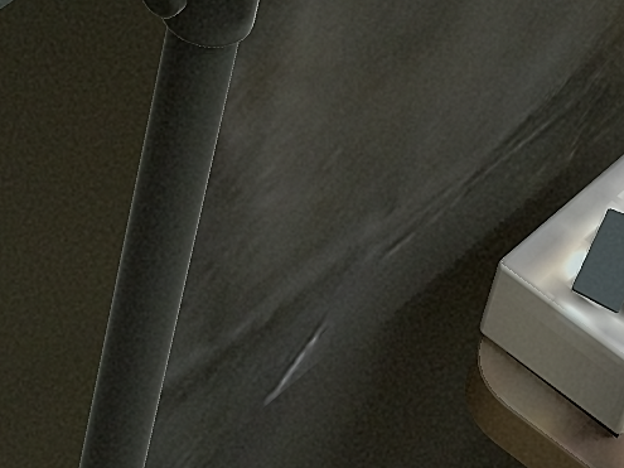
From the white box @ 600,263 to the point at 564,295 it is 22 mm.
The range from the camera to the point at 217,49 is 901 mm.
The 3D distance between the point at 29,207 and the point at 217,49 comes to 1440 mm.
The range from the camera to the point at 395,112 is 1093 mm.
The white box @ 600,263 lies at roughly 1163 mm from the camera.
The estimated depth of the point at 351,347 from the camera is 1212 mm.
